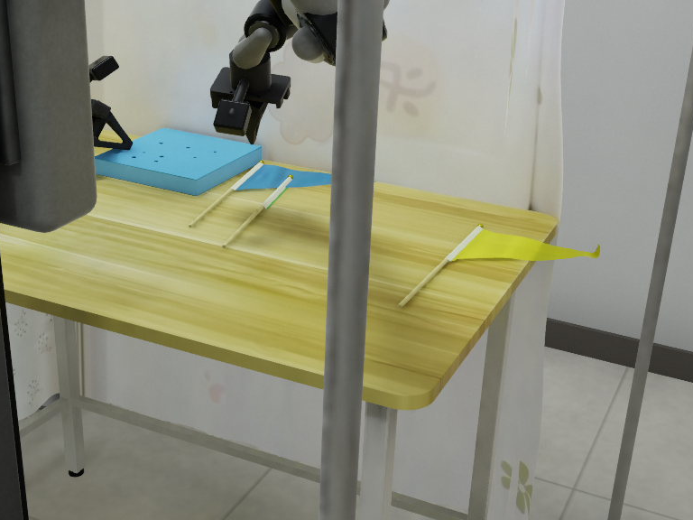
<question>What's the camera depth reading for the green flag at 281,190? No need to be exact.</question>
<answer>5 feet</answer>
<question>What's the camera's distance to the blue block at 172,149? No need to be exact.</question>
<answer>6 feet</answer>
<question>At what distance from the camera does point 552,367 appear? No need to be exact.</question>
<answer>9 feet</answer>
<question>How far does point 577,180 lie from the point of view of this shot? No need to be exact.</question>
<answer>8 feet</answer>
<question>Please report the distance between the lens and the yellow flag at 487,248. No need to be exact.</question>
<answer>5 feet</answer>
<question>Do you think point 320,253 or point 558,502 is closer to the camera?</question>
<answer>Point 320,253</answer>
